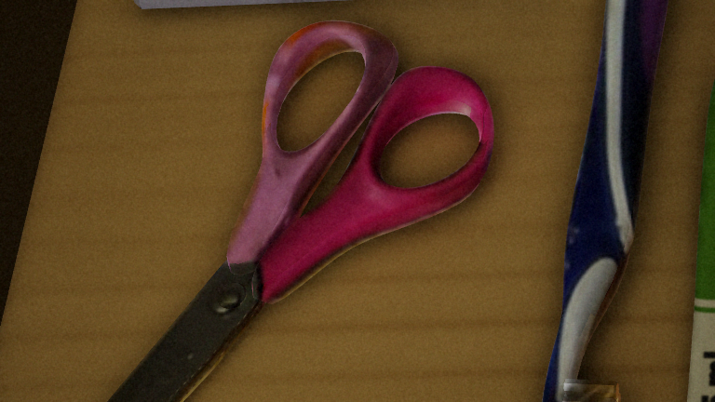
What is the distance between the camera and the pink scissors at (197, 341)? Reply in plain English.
The distance from the camera to the pink scissors at (197, 341) is 0.545 metres.
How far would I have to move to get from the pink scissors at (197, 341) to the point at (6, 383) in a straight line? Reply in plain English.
As the crow flies, the pink scissors at (197, 341) to the point at (6, 383) is 0.042 metres.
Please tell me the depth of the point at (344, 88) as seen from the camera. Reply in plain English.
The distance between the lens and the point at (344, 88) is 0.583 metres.
